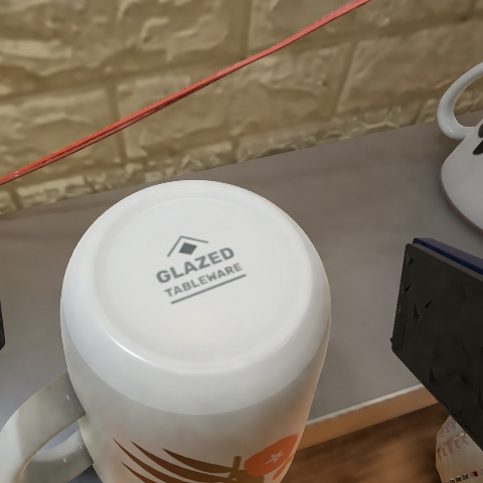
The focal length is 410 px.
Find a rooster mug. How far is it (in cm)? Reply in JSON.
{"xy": [247, 322], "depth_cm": 7.6}
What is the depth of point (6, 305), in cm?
18.1
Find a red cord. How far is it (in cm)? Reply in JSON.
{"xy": [34, 167], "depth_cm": 18.7}
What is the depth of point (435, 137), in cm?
25.0
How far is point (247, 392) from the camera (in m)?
0.070
